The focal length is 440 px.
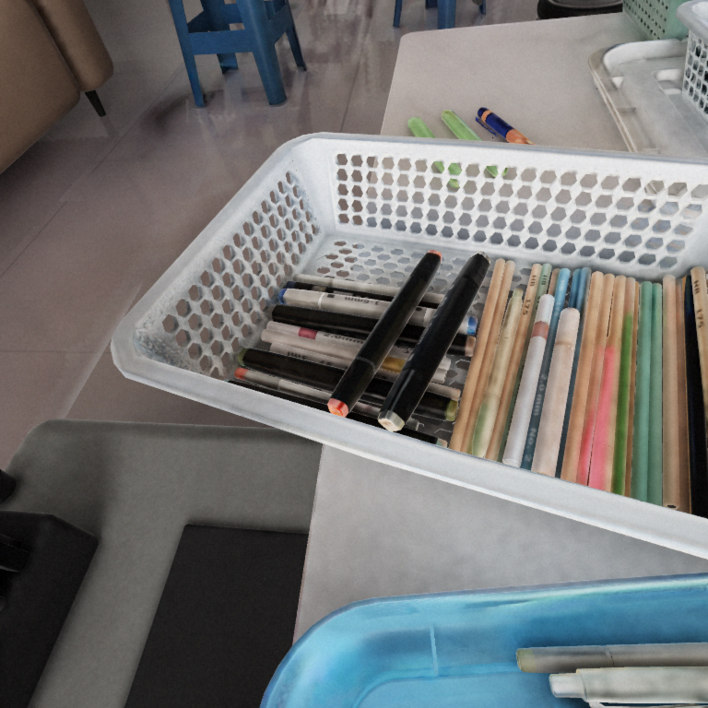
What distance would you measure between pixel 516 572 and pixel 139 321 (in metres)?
0.241

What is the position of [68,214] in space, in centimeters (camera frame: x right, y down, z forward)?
(-83.9, -41.1, 128.7)

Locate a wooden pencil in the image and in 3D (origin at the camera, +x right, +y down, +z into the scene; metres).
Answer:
[497,273], at (0.110, -0.062, 0.336)

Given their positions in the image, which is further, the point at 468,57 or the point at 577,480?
the point at 468,57

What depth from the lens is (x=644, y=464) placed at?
233mm

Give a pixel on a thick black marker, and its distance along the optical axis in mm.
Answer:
[449, 317], 278 mm

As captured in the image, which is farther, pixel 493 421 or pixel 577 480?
pixel 493 421

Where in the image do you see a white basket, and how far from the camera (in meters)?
[140, 339], 0.244 meters

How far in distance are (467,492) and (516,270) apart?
18.7 cm

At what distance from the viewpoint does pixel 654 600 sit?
0.193 meters

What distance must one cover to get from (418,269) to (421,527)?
175mm

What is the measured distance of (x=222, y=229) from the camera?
295 mm

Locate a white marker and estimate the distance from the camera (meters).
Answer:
(532,376), 0.265 meters

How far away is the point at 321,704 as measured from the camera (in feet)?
0.633

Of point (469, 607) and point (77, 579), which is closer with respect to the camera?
point (469, 607)

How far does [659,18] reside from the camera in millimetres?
541

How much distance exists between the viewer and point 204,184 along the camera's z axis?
1304 millimetres

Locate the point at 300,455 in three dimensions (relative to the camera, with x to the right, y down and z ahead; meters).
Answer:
(-0.063, 0.120, 0.516)

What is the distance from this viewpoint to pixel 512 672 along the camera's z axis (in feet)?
0.607

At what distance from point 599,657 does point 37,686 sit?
19.13 inches

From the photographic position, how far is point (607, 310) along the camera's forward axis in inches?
11.56
